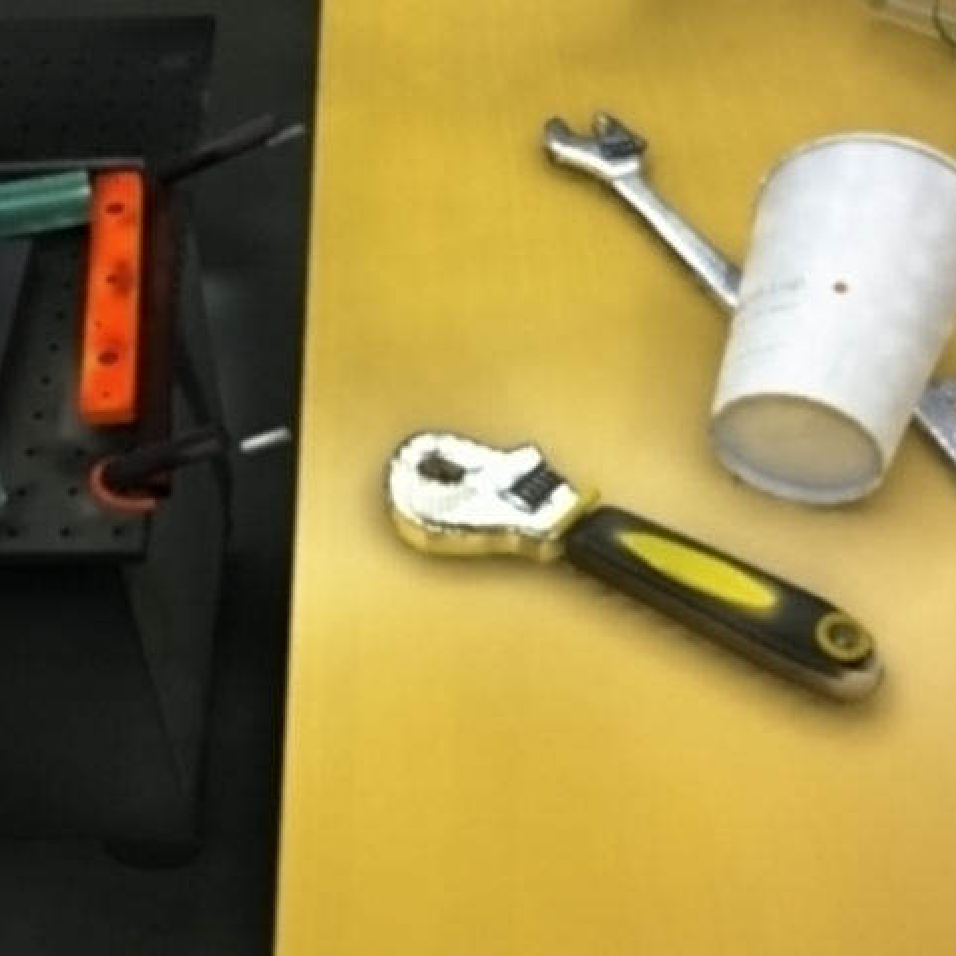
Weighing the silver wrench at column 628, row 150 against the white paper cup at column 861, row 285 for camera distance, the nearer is the white paper cup.
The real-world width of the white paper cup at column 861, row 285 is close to 7.1 centimeters.
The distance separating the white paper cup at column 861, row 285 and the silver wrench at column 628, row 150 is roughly 16.9 centimeters.
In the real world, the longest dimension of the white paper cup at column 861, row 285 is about 12.8 centimeters.
